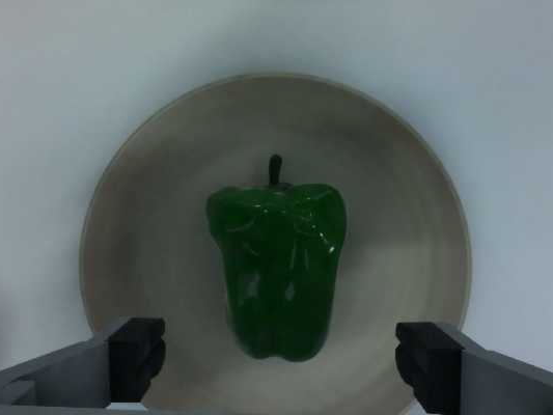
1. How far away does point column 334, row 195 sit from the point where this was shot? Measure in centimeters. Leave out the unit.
10.6
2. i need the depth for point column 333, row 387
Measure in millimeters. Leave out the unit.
172
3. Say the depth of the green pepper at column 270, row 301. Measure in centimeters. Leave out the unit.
11.6
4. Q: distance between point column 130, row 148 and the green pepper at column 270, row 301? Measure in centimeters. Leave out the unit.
11.6
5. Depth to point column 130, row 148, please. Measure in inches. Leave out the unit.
5.6
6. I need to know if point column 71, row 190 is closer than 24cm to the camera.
yep
